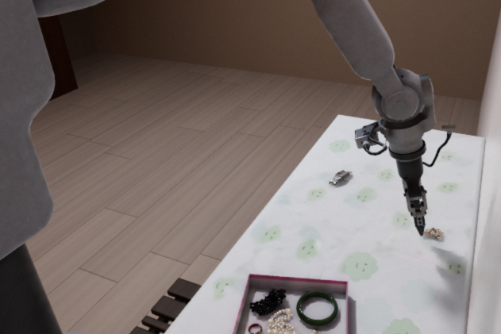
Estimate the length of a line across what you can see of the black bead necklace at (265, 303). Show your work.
Real span ≈ 6.6 cm
Edges: (255, 311), (285, 290)
Apparent span = sqrt((285 - 255)^2 + (311 - 290)^2) = 37 px
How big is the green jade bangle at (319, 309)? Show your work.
Real span ≈ 7.5 cm
Edges: (296, 309), (338, 309)
Apparent span = 338 - 296 = 42 px
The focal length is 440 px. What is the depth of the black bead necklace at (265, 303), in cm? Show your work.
Distance from the camera = focal length * real span / apparent span = 440 * 6.6 / 37 = 78.5 cm
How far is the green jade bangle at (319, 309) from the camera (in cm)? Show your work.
Distance from the camera = focal length * real span / apparent span = 440 * 7.5 / 42 = 78.6 cm
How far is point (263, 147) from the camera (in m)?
2.423
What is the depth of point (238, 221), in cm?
185.5
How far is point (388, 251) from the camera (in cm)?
93.2
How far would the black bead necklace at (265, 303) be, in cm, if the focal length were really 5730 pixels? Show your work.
Distance from the camera = focal length * real span / apparent span = 5730 * 6.6 / 37 = 1022.1 cm
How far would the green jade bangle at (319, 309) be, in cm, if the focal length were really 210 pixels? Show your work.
Distance from the camera = focal length * real span / apparent span = 210 * 7.5 / 42 = 37.5 cm
